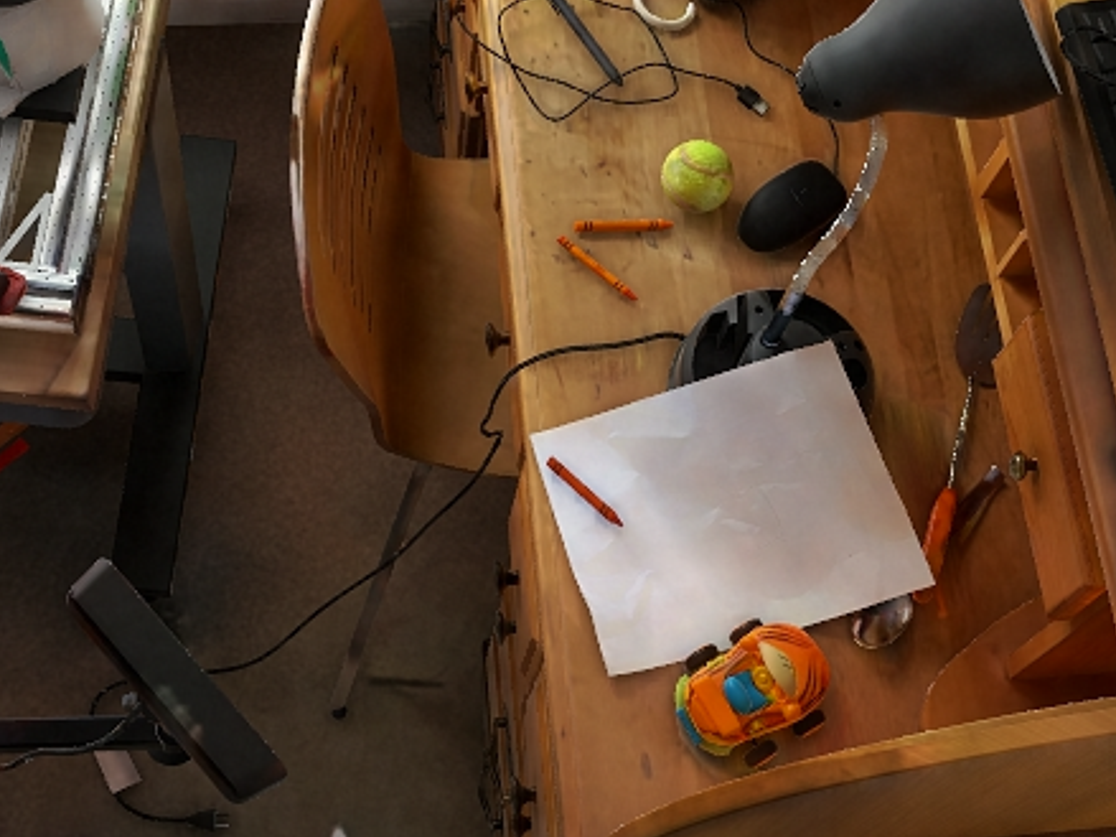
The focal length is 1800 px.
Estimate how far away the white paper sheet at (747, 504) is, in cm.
143.0
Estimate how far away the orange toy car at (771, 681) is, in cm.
138.7
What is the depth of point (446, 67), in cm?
223.0
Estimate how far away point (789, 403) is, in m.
1.417
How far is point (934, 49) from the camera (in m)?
1.089
